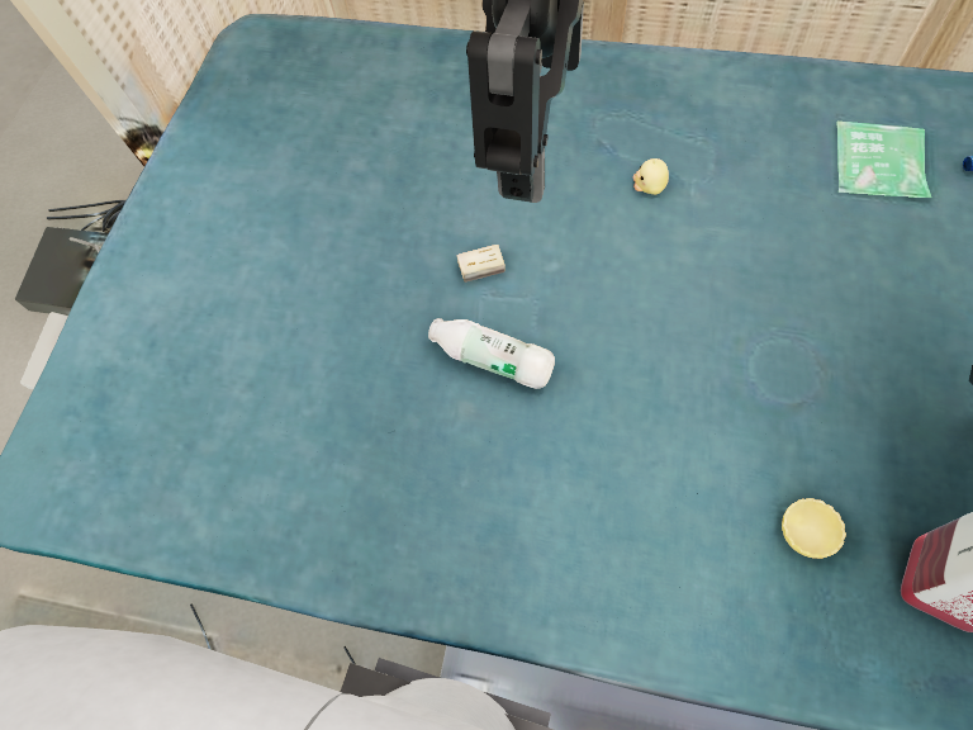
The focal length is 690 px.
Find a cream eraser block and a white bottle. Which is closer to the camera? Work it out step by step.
Cream eraser block: pixel (482, 266), depth ≈ 69.0 cm
White bottle: pixel (509, 363), depth ≈ 61.8 cm
Comparison: 61.8 < 69.0
Answer: white bottle
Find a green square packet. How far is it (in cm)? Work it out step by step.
Location: (873, 152)
Edge pixels: (837, 156), (924, 162)
Span in the image = √((924 − 837)² + (162 − 156)²) = 87 px
Real span ≈ 8.7 cm
Distance = focal length × real span / span in the image = 690 × 8.7 / 87 = 69.0 cm
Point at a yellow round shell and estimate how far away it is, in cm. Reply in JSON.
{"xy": [821, 522], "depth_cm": 56.7}
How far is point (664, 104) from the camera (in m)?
0.791
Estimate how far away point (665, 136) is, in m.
0.770
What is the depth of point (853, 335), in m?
0.646
